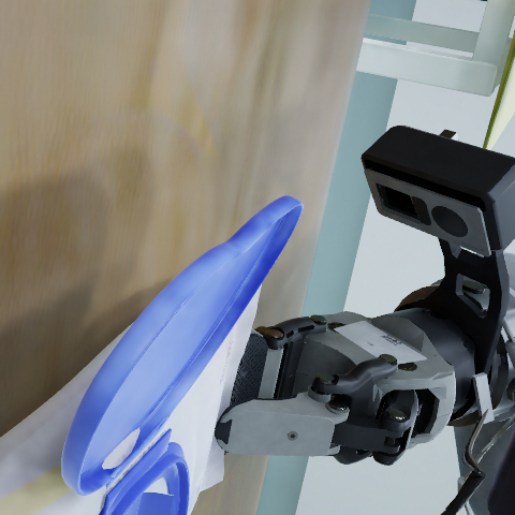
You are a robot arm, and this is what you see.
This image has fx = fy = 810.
side shift to align with the spot at column 378, row 184	Right 8.3 cm
side shift to align with the spot at column 441, row 365	Right 11.7 cm
side shift to align with the spot at column 393, row 191	Right 9.5 cm
TCP advance needed to reach the spot at column 393, row 191	21.9 cm
